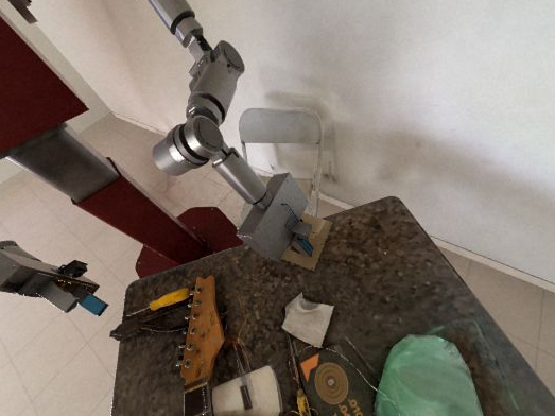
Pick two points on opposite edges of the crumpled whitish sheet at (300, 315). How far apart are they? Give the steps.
Real size ≈ 8.8 cm
Edge pixels: (285, 309), (327, 327)
Size in the image = √((327 - 285)² + (327 - 309)²) = 46 px
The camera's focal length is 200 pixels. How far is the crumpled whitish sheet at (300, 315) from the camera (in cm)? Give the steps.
Depth = focal length · real size / size in the image = 200 · 8.8 / 46 = 38.3 cm
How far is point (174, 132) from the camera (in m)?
0.267
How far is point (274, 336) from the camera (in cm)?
40.6
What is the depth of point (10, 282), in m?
0.325
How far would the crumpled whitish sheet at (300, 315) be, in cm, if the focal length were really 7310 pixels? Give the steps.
Depth = focal length · real size / size in the image = 7310 · 8.8 / 46 = 1398.4 cm
